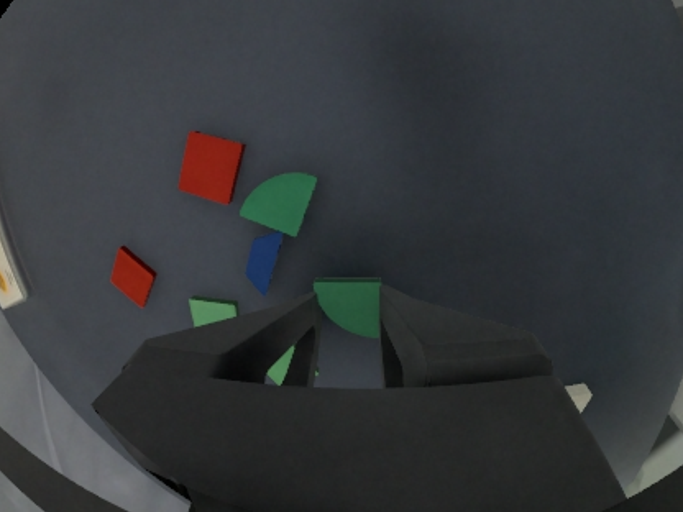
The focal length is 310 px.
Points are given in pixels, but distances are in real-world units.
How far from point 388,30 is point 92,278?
19.4 centimetres

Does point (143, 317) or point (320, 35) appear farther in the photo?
point (143, 317)

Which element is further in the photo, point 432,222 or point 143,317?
point 143,317

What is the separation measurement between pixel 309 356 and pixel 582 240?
13.1 cm

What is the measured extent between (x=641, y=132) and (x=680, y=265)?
102mm

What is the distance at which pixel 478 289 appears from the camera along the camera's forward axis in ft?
0.411

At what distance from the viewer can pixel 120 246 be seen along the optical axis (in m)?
0.126

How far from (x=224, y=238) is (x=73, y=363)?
0.205 metres

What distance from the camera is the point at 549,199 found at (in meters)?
0.107

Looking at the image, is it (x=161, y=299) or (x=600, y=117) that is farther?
(x=161, y=299)

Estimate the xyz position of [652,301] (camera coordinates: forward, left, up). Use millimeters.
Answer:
(120, -196, -27)

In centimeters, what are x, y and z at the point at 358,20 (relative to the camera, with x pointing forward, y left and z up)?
(8.9, -0.4, 8.6)

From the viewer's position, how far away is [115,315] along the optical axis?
5.83 inches

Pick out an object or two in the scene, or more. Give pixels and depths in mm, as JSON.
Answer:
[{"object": "peg stand", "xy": [23, 286], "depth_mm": 139}]

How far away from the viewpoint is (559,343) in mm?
134

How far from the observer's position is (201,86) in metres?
0.101

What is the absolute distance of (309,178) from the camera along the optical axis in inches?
4.26

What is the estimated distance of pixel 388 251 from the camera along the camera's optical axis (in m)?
0.122
